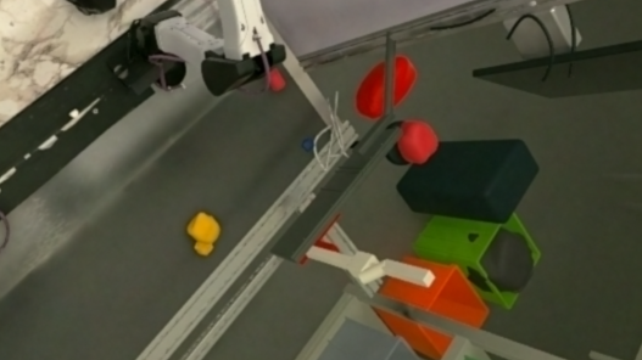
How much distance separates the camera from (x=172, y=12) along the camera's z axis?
905 mm

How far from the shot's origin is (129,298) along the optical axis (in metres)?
1.028

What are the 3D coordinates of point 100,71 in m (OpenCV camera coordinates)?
(-0.479, -0.235, 0.960)

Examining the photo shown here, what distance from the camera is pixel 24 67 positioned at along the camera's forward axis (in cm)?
87.3

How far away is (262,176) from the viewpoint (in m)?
1.211

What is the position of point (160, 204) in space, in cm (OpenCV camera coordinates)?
(-37.2, 5.1, 105.7)

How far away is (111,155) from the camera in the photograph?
98.5cm

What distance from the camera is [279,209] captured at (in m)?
1.248

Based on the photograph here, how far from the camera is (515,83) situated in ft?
3.012

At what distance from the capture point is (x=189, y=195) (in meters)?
1.097

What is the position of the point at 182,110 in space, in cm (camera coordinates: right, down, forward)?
(-33.2, -16.5, 107.5)

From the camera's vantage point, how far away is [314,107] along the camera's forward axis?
129.7 cm
